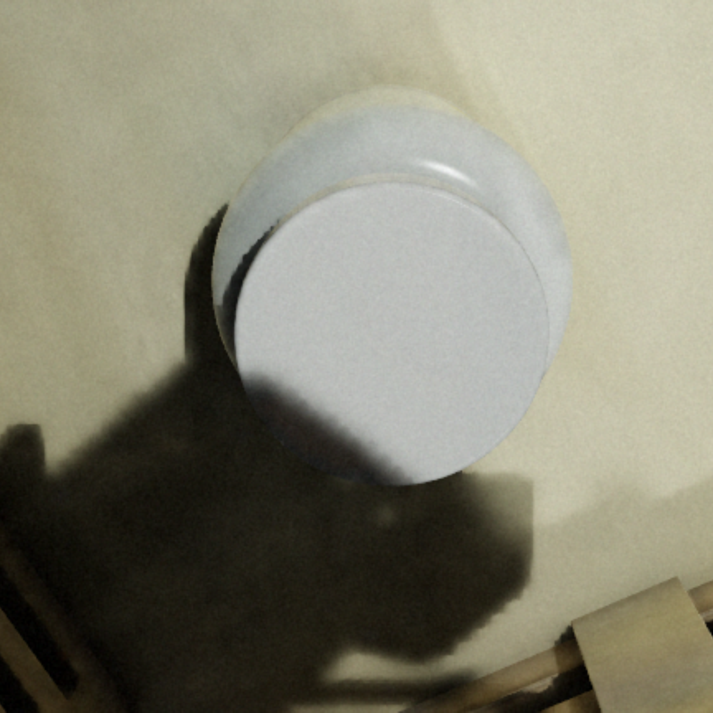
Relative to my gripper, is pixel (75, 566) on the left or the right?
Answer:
left
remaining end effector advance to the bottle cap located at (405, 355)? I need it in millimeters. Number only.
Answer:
21
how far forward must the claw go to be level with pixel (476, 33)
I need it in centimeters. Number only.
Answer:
12.2
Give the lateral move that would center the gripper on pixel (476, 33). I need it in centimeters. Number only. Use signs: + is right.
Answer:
2.0
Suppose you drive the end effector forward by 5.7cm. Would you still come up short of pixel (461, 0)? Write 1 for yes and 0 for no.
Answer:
1
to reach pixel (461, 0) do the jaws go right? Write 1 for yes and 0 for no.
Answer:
1
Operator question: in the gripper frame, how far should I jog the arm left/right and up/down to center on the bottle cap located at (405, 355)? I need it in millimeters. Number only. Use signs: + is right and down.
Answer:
2, -18
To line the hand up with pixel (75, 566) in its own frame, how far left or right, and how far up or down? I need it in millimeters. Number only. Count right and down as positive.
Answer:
-78, 72
